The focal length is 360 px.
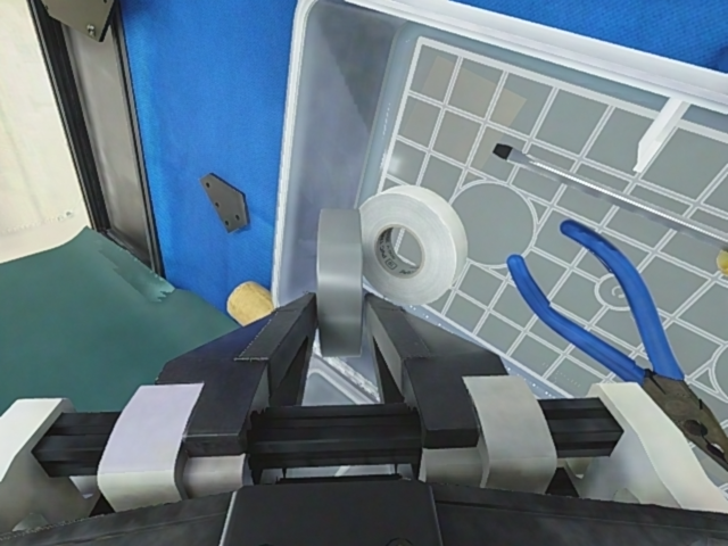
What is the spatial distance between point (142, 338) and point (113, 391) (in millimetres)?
72

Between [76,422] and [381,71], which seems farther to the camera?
[381,71]

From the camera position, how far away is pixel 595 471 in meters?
0.092

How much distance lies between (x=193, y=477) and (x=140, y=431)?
0.045ft

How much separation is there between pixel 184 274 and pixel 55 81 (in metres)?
0.257

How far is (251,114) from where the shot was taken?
277 mm

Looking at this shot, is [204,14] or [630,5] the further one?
[204,14]

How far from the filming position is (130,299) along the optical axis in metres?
0.462

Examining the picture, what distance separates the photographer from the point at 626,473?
82mm

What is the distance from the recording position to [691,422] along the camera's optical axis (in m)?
0.175

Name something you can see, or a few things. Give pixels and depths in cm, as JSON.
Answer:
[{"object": "white tape roll", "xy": [404, 276], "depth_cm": 22.4}, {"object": "blue-handled pliers", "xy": [671, 379], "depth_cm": 16.7}, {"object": "gusset", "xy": [231, 212], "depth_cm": 33.7}, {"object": "gray tape roll", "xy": [342, 290], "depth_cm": 14.8}]

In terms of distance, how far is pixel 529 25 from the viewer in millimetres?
96

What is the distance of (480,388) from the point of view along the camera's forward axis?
80 millimetres

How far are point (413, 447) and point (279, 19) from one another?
25.8cm

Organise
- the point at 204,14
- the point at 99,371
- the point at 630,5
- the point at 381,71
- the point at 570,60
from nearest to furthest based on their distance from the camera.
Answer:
the point at 570,60 → the point at 630,5 → the point at 381,71 → the point at 204,14 → the point at 99,371

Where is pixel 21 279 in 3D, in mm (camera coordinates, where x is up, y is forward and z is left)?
(-8, 464, 443)

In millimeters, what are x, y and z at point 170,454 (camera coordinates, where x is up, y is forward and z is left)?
(-34, 68, 36)

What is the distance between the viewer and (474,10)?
0.333 feet
